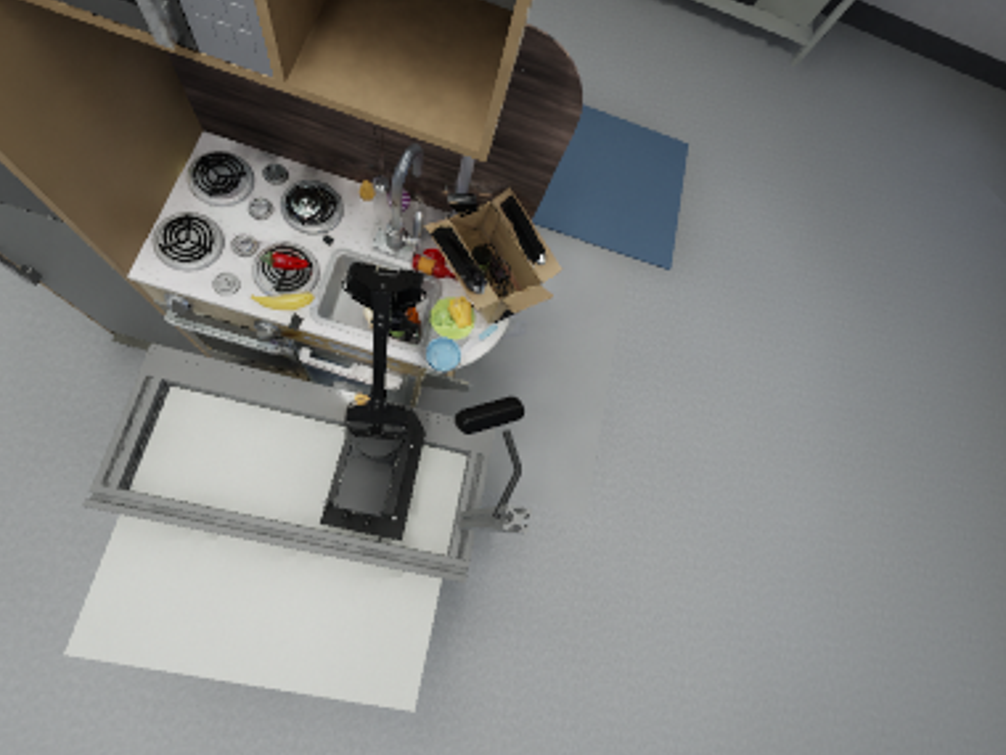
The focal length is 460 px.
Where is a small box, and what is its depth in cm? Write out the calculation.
Position in the image: (475, 231)
Opposite edges: (459, 193), (520, 291)
Size in pixels = √((520 − 459)² + (291 − 193)²) = 115 px
Real size ≈ 24.9 cm
Distance = focal length × real size / size in pixels = 460 × 24.9 / 115 = 99.6 cm
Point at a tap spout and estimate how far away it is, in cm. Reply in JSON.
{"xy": [411, 152], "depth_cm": 84.0}
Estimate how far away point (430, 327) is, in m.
1.021
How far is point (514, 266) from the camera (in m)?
1.033
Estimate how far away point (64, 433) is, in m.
1.343
